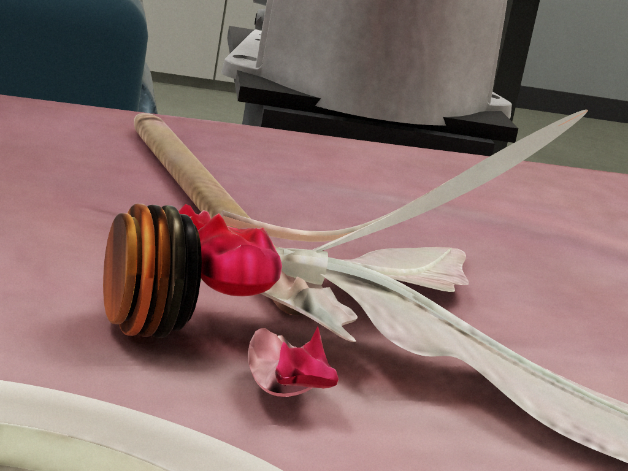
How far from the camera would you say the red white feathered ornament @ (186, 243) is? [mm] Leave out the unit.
412
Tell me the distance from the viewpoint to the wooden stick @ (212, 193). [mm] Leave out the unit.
552
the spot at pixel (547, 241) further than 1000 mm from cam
Nope
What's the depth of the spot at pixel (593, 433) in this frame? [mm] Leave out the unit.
398
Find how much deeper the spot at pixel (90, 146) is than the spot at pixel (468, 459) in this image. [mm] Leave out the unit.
242
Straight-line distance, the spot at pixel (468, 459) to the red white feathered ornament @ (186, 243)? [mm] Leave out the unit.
109
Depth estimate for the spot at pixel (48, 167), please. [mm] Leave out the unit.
583
